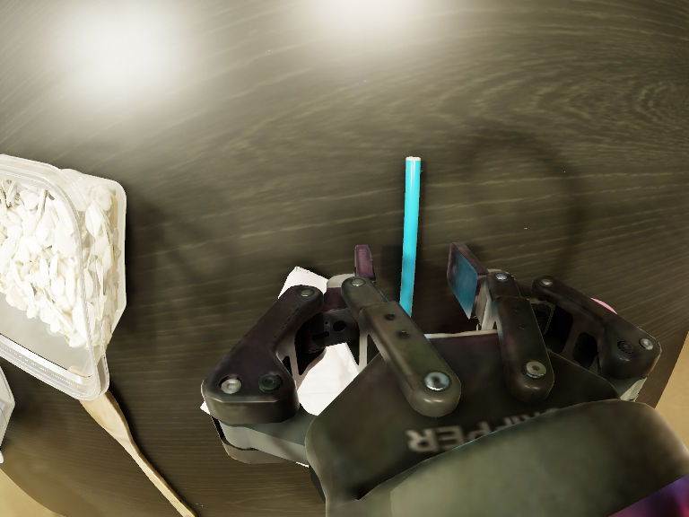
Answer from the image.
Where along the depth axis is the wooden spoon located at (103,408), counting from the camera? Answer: 23.3 cm
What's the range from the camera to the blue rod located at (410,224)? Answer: 17.3 cm
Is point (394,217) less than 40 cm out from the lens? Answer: yes
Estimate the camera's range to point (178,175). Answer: 16.7 cm
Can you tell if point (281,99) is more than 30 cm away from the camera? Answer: no
